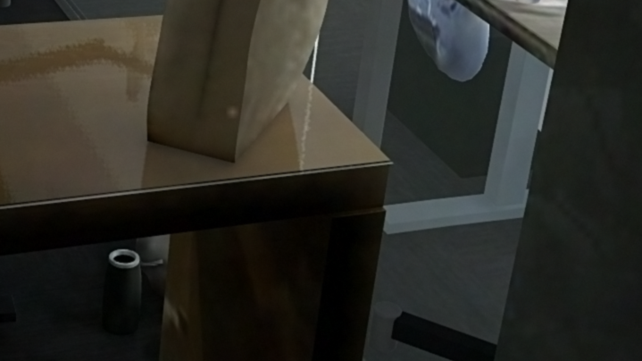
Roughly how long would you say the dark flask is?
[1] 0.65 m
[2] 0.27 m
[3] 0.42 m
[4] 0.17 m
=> [4]
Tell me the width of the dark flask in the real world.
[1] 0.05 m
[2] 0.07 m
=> [2]
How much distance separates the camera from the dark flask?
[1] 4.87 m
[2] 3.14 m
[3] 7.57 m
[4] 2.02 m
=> [2]
